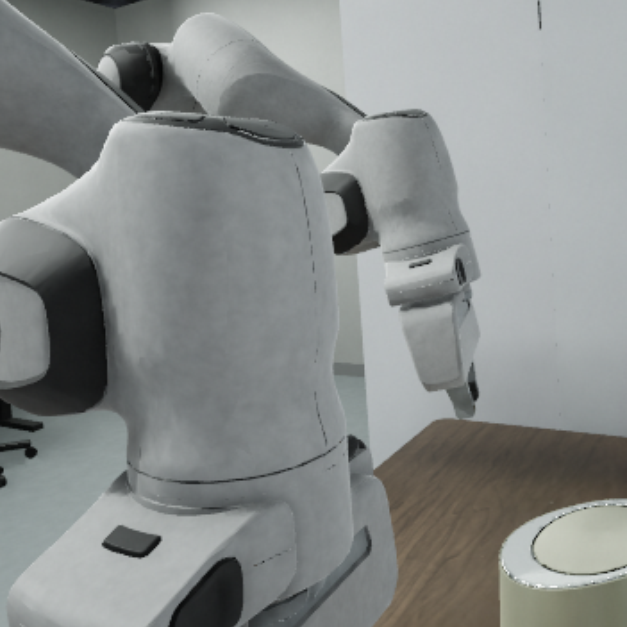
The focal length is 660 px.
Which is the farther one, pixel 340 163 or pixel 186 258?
pixel 340 163

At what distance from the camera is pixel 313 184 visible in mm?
247

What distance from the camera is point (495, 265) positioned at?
121.5cm

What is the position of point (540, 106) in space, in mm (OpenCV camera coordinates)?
(400, -365, 1119)

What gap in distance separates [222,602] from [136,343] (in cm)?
8.9

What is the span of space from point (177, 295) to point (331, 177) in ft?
1.476

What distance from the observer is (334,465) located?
259 millimetres

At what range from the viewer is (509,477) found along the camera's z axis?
1.022 meters

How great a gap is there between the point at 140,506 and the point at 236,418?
0.050m

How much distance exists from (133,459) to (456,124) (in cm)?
108.6

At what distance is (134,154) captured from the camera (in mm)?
231

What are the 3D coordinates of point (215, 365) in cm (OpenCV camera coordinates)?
(-3.3, 1.7, 23.0)

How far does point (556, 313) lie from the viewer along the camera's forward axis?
1.172 metres

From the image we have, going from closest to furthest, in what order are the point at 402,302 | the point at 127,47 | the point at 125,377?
the point at 125,377, the point at 402,302, the point at 127,47

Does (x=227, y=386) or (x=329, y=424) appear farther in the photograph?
(x=329, y=424)

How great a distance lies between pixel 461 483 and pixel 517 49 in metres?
0.742

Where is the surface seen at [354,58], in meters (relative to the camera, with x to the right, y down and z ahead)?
(0.083, -0.515, 1.289)

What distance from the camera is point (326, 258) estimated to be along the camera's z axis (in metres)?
0.251

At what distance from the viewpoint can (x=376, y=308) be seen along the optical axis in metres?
1.365

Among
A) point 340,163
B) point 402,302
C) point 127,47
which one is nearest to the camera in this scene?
point 402,302

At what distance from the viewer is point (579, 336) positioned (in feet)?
3.799

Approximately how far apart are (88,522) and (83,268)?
9.1cm

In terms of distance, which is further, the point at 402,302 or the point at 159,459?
the point at 402,302
